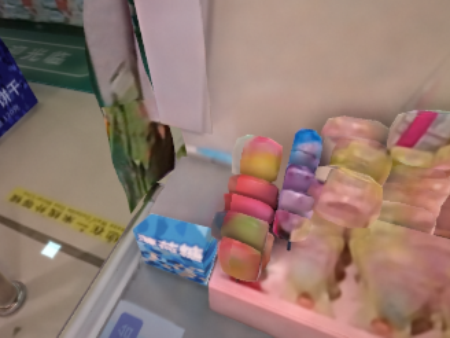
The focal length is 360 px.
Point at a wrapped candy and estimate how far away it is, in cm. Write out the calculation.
Position in the image: (301, 183)
Edges: (285, 175), (312, 181)
Apparent span = √((312 − 285)² + (181 − 175)²) = 28 px
True span ≈ 2.3 cm
Distance from the camera = focal length × true span / apparent span = 360 × 2.3 / 28 = 29.6 cm
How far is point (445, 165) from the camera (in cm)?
28.7
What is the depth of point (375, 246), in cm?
31.5
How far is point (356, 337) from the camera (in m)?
0.301
